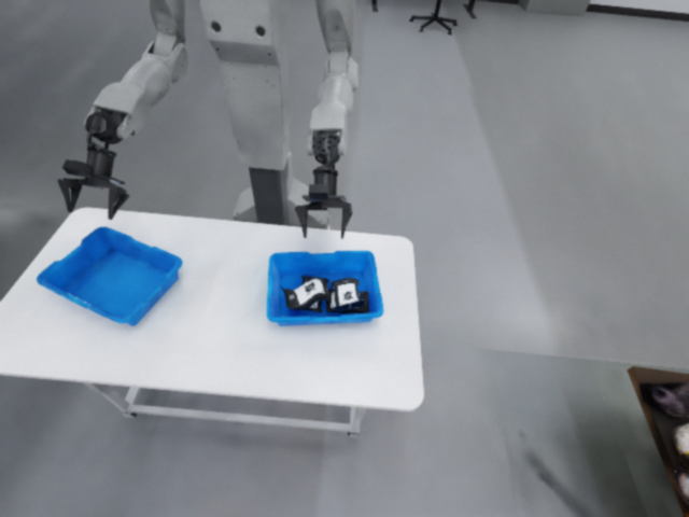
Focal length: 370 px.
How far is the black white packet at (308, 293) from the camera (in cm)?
105.1
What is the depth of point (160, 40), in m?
1.144
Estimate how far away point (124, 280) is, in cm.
111.1
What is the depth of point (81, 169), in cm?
81.9
